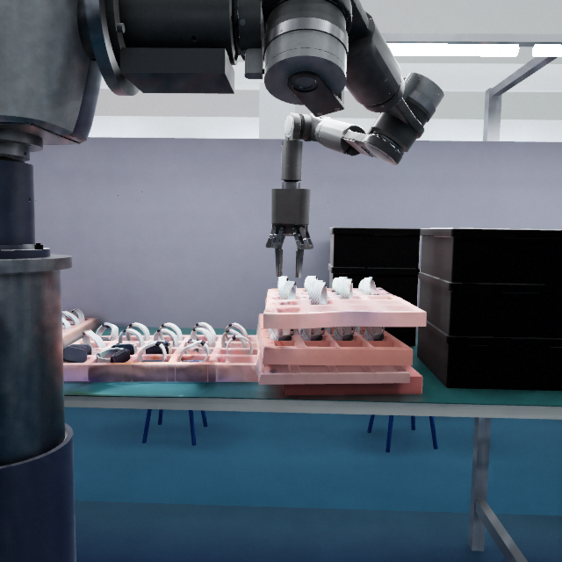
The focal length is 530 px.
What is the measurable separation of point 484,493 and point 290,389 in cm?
109.0

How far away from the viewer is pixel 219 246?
174.1cm

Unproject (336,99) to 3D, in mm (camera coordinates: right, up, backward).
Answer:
(66, 215, -628)

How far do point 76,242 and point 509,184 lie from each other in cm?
141.8

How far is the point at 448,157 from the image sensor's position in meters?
1.692

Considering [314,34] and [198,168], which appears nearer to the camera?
[314,34]

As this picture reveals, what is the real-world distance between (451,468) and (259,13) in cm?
230.9

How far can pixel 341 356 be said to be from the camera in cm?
102.5

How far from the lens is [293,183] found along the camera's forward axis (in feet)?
3.952

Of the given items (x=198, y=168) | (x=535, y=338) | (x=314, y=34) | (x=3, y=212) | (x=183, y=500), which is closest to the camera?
(x=314, y=34)

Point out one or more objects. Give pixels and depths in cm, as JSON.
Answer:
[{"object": "pink tray", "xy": [338, 310], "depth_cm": 104.9}, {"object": "watch", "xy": [320, 291], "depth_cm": 113.1}]

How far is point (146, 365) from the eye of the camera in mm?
1139

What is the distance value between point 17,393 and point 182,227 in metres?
1.161

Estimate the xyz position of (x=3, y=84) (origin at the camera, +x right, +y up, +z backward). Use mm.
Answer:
(-289, 205, -554)

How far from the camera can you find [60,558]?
2.208 ft

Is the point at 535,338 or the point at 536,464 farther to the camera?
the point at 536,464

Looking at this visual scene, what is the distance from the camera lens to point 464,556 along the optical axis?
1763 mm

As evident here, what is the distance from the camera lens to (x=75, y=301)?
1.774 metres
